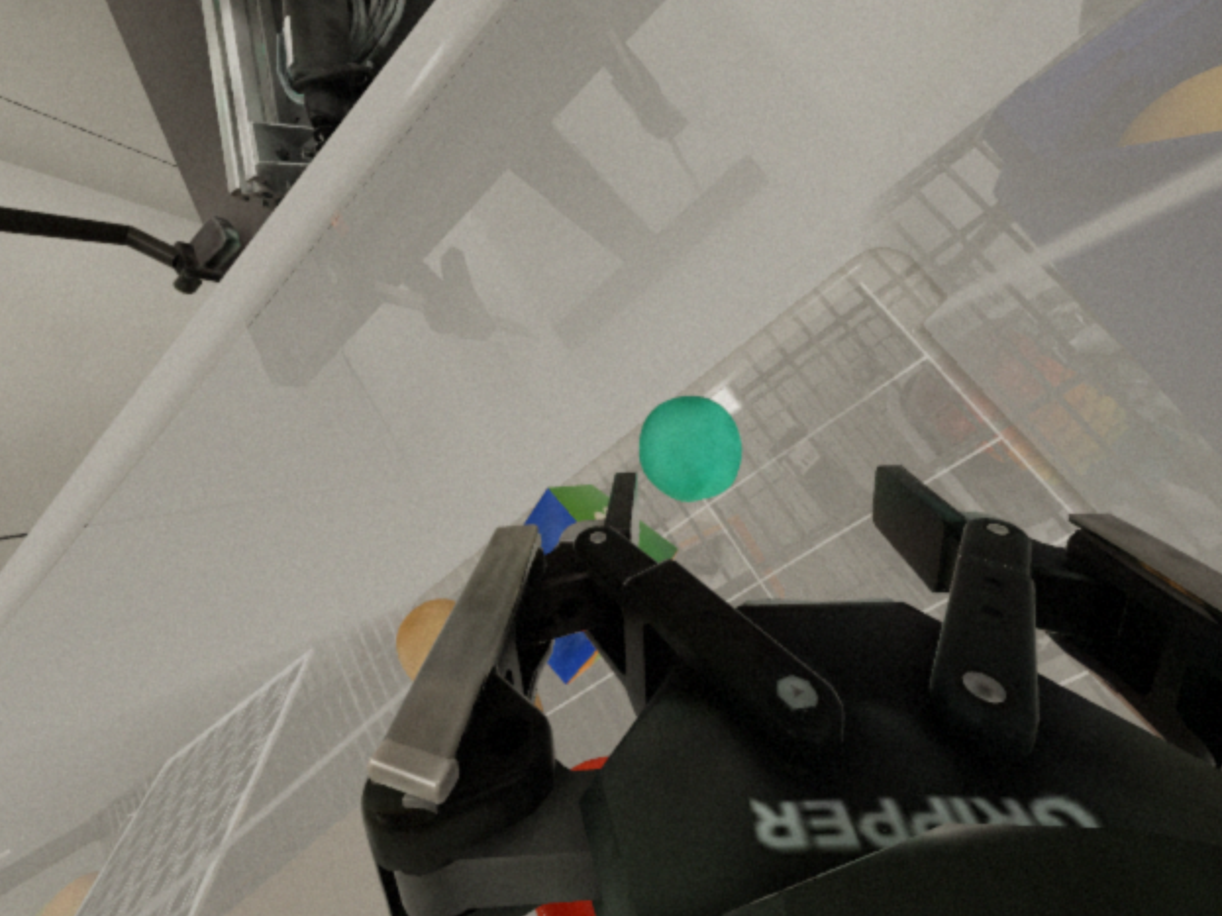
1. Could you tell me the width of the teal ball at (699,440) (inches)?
2.4 inches.
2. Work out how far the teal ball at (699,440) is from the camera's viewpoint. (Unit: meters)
0.258 meters.
